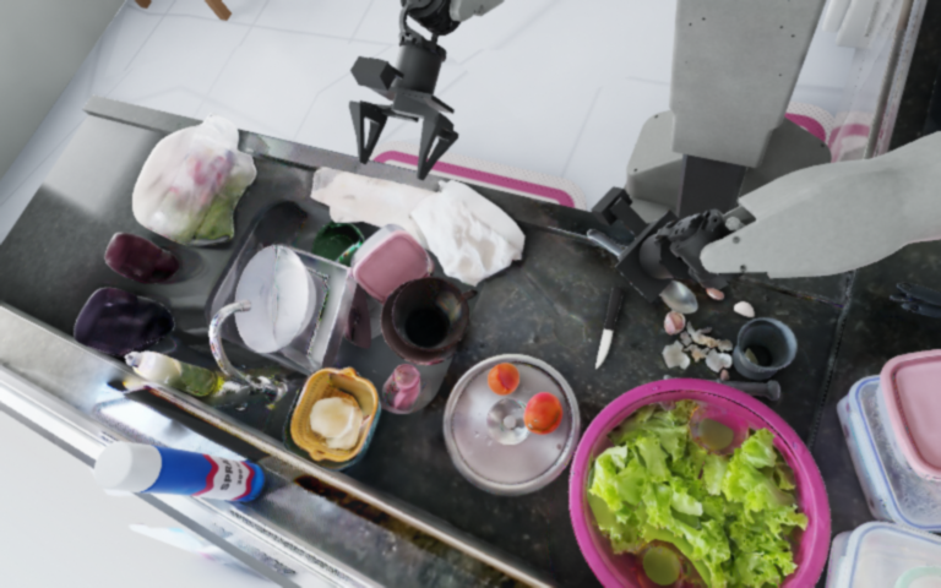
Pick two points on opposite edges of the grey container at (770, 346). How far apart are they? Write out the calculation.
Actual size ≈ 7.3 cm
Edges: (745, 323), (777, 369)
Size in the image = √((777 - 745)² + (369 - 323)²) = 56 px
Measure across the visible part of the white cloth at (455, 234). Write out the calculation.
Actual size ≈ 14.6 cm
Edges: (431, 249), (499, 208)
Size in the image = √((499 - 431)² + (249 - 208)²) = 79 px
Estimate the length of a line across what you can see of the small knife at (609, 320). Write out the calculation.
Actual size ≈ 13.9 cm
Edges: (598, 367), (618, 286)
Size in the image = √((618 - 598)² + (367 - 286)²) = 83 px
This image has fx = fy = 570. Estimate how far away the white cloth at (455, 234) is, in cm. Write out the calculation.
Depth = focal length × actual size / size in the image = 570 × 14.6 / 79 = 105.3 cm
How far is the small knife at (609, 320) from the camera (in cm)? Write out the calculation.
Depth = focal length × actual size / size in the image = 570 × 13.9 / 83 = 95.5 cm
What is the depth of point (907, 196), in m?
0.51
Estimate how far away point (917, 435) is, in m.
0.61
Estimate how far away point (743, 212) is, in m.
0.62
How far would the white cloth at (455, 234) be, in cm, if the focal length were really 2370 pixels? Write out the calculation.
Depth = focal length × actual size / size in the image = 2370 × 14.6 / 79 = 438.0 cm
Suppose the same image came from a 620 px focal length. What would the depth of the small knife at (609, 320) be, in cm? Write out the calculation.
Depth = focal length × actual size / size in the image = 620 × 13.9 / 83 = 103.8 cm
